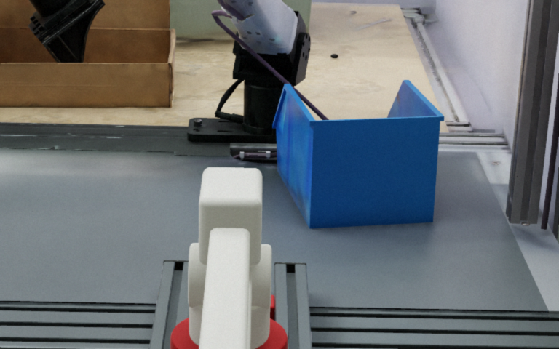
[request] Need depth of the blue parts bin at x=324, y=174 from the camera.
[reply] Somewhere near 1.43 meters.
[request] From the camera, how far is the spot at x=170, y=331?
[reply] It's roughly 1.17 meters from the lens.
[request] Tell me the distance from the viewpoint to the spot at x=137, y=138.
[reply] The camera is 1.70 meters from the spot at x=137, y=138.
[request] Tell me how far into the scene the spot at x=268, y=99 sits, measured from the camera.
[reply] That's 1.68 meters.
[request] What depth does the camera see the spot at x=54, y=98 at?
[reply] Depth: 1.83 meters.
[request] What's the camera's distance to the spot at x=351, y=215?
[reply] 1.45 meters or so.
